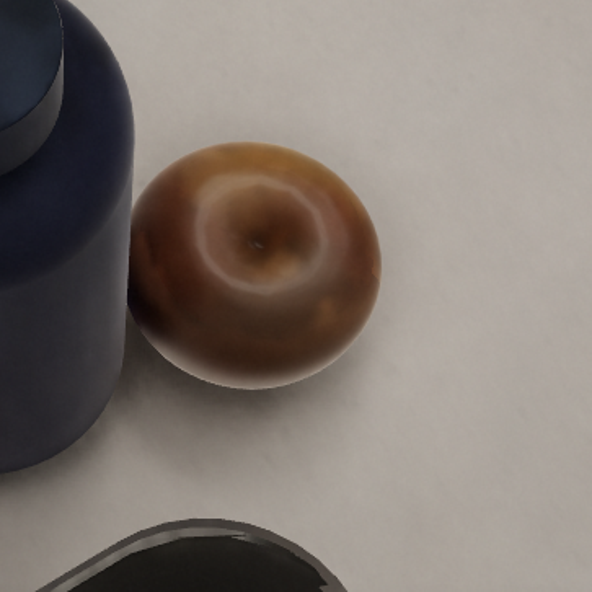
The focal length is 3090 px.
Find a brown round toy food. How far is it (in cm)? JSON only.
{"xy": [269, 286], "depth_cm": 76.5}
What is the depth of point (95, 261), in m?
0.669
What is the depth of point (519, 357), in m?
0.823
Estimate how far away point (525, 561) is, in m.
0.805
